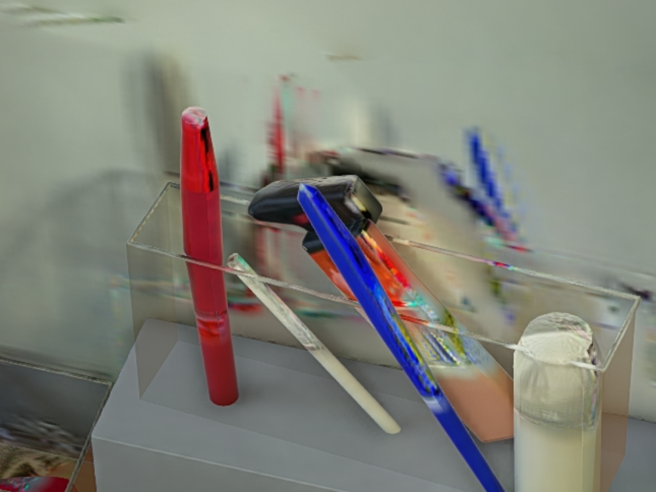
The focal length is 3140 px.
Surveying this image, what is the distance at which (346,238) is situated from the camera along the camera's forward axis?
1162 millimetres

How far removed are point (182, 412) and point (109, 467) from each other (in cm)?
3.7

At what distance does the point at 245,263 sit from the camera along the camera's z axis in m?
1.217

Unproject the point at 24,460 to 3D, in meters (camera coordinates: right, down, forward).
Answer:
(-0.134, 0.095, 1.388)

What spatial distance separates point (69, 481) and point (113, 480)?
3.3 centimetres

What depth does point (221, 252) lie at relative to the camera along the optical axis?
1215mm

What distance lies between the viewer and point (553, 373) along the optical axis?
1171 mm

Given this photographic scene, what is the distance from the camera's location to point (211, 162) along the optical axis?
3.838ft

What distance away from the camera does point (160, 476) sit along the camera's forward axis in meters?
1.271

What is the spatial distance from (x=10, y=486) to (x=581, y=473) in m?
0.259

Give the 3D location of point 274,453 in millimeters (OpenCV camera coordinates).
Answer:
(-22, 83, 1258)

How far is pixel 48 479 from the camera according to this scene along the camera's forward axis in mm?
1327

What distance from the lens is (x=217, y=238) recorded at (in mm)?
1205

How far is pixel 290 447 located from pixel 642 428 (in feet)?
0.465
